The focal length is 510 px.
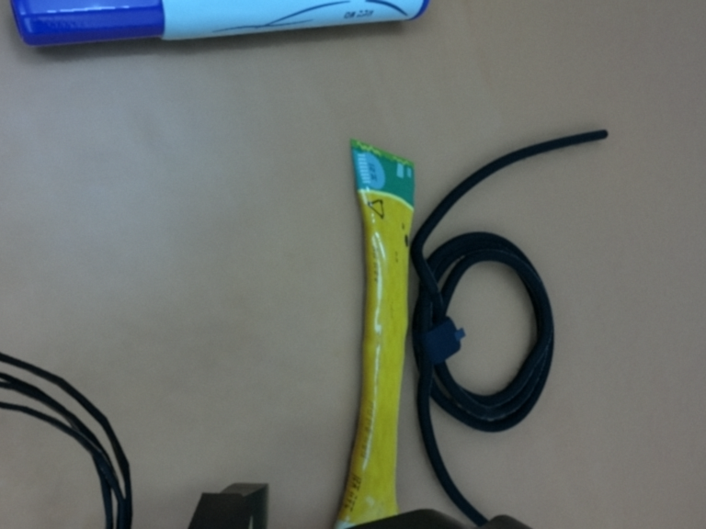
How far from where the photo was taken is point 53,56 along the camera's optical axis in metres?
0.135

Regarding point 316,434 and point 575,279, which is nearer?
point 316,434

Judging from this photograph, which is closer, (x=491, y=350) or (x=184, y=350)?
(x=184, y=350)

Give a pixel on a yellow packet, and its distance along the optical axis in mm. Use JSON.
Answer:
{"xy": [392, 199], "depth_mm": 188}

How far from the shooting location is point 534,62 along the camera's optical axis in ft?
0.789

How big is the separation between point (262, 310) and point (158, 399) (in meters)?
0.042

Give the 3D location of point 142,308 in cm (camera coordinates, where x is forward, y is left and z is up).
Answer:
(14.5, 6.2, -1.3)

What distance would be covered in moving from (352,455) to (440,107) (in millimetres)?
138

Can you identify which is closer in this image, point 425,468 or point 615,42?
point 425,468

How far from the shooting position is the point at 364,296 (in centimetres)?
18.7

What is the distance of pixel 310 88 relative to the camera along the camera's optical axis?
0.583ft

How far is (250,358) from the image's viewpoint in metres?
0.162

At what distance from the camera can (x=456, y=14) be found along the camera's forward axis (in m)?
0.216

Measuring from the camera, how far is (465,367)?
212 mm

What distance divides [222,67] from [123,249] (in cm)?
6.6

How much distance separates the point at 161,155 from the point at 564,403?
0.670 ft

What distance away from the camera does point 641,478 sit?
272mm

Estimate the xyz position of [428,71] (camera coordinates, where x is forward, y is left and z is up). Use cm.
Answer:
(20.7, -3.0, 7.7)

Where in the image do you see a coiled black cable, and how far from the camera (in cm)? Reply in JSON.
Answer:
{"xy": [434, 348], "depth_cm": 18.8}
